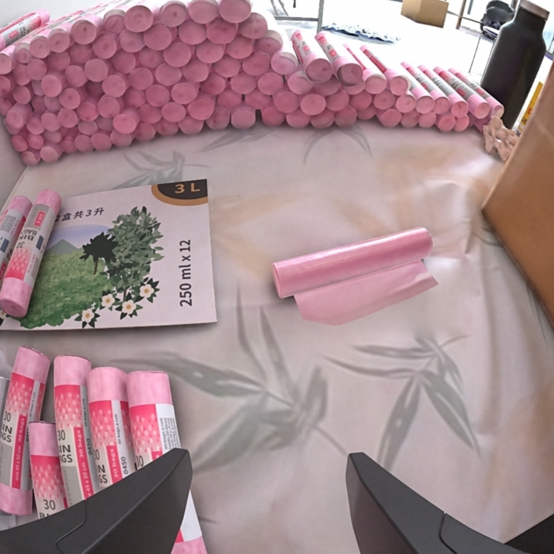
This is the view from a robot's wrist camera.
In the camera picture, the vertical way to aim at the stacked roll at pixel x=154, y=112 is up.
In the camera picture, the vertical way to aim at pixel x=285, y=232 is up.
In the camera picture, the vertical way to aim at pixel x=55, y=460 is down.
